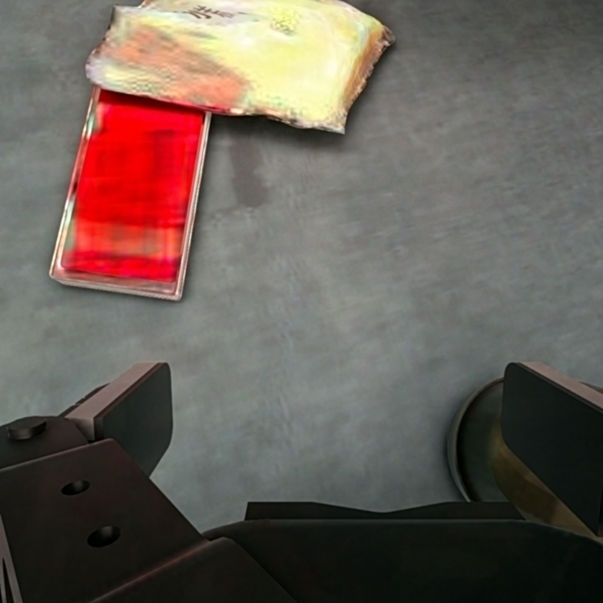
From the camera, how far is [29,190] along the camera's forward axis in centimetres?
27.1

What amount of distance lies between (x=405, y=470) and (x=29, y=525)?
22.8 cm

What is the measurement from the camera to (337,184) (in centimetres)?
27.6

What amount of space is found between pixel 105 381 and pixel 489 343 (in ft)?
0.732

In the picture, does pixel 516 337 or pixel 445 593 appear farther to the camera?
pixel 516 337

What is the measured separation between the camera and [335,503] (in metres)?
0.231

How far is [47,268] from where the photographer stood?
25.9cm

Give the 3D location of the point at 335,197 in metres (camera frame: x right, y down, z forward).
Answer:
(0.022, -0.066, 0.274)

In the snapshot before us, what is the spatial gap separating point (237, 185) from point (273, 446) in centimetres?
16.1

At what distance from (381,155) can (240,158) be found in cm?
9.2

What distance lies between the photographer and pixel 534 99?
0.294 m

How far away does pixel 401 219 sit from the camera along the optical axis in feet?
0.889

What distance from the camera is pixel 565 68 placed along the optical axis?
0.300 m

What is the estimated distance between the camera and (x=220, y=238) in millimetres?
266

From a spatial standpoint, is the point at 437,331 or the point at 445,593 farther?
the point at 437,331

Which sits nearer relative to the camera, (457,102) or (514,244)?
(514,244)

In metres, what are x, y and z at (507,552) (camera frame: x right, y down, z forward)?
(0.020, 0.024, 0.041)
